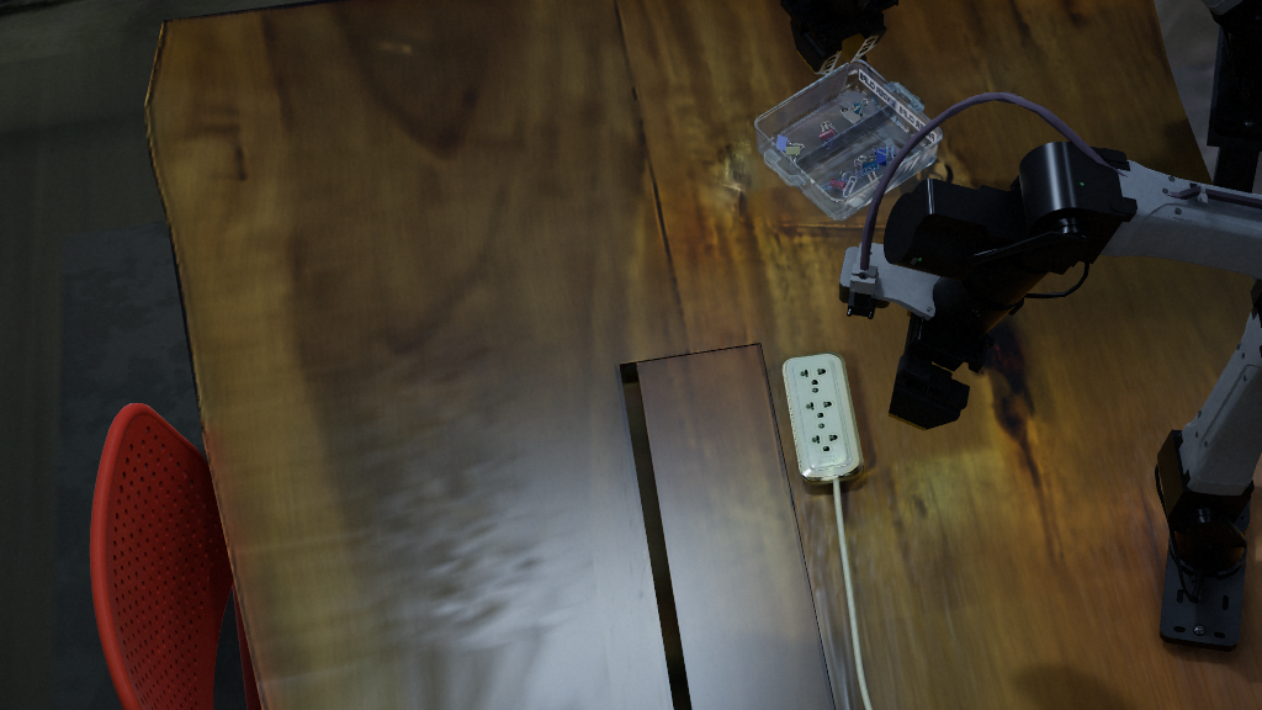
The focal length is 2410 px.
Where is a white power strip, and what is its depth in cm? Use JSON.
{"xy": [818, 449], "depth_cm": 231.2}
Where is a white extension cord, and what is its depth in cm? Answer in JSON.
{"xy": [836, 488], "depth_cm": 229.2}
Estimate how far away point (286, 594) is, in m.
2.284
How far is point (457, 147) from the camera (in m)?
2.615
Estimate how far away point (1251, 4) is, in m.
2.450
